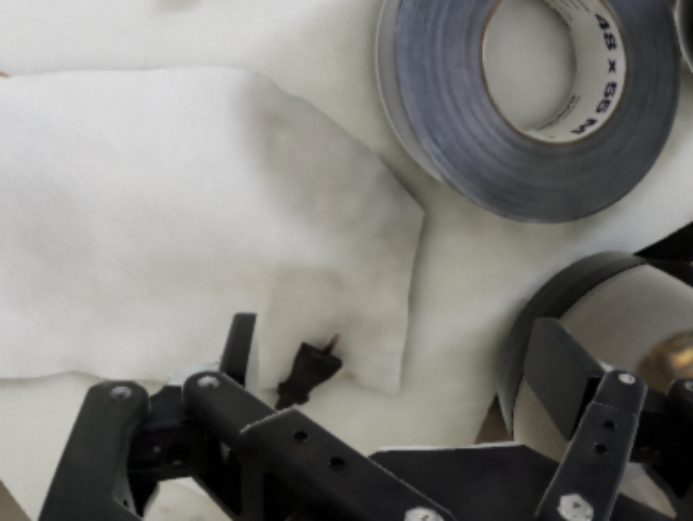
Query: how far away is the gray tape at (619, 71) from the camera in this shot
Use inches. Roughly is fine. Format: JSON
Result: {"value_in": 9}
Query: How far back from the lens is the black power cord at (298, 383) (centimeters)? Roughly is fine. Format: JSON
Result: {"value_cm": 29}
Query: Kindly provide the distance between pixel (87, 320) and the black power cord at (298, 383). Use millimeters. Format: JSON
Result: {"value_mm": 124}
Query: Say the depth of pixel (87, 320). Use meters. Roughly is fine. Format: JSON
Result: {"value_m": 0.27}
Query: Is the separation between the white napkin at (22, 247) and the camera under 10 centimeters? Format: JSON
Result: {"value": false}
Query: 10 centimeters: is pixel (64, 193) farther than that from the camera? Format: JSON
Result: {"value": true}
